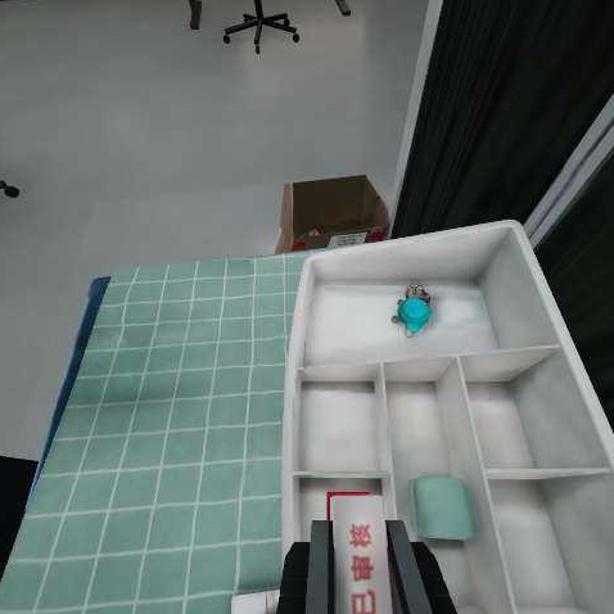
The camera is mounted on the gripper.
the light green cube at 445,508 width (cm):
3.0
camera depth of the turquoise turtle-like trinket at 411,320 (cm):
23.1
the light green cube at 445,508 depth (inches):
6.1
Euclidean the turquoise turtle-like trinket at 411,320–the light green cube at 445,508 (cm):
11.6
